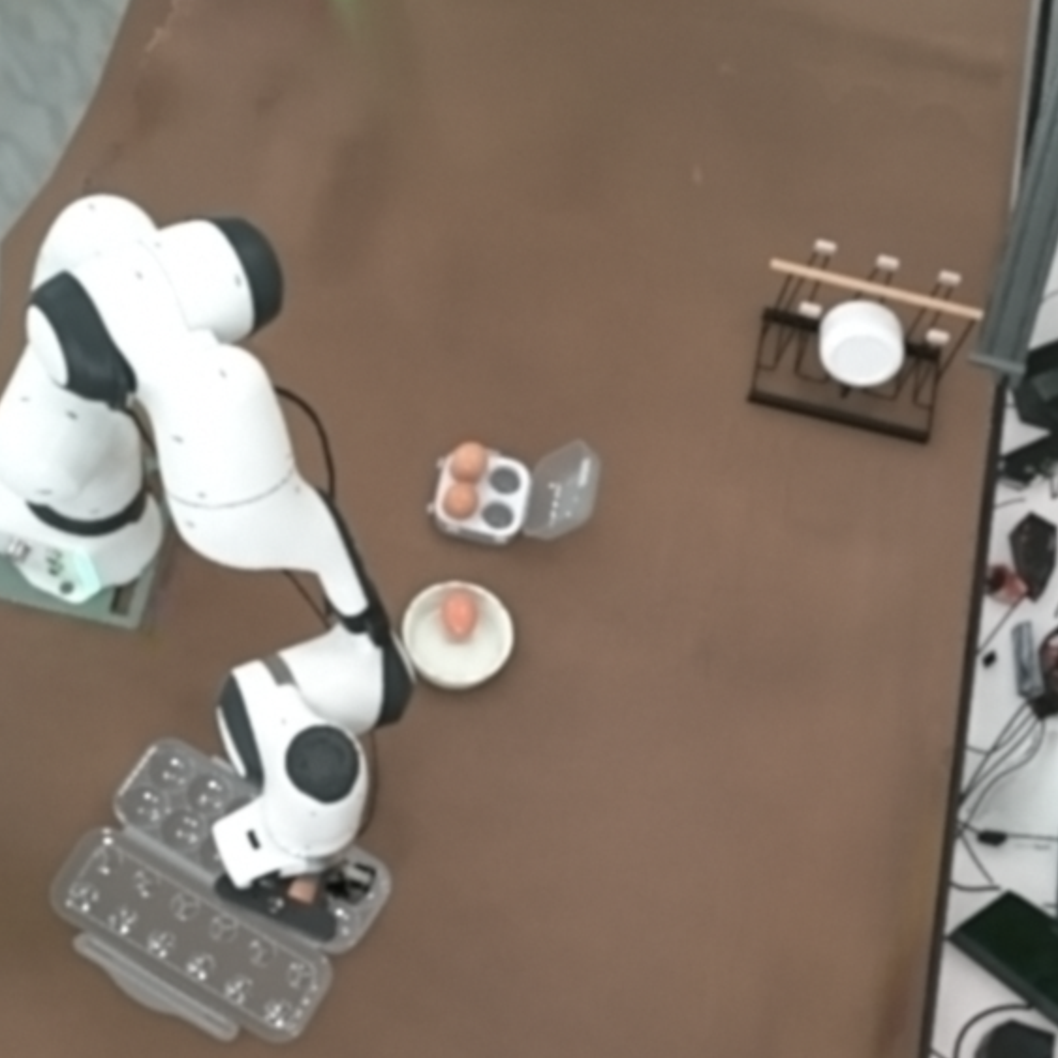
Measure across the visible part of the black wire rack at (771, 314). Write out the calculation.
Real size ≈ 20.9 cm
Opposite edges: (843, 424), (884, 255)
Size in pixels = √((884 − 843)² + (424 − 255)²) = 174 px
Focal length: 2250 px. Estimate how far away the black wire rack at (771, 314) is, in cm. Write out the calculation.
Distance from the camera = focal length × real size ÷ size in pixels = 2250 × 20.9 ÷ 174 = 270.3 cm
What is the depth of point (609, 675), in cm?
252.1
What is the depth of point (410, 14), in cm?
283.5
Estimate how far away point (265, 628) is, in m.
2.48
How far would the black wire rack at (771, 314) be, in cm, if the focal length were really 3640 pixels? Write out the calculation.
Distance from the camera = focal length × real size ÷ size in pixels = 3640 × 20.9 ÷ 174 = 437.2 cm
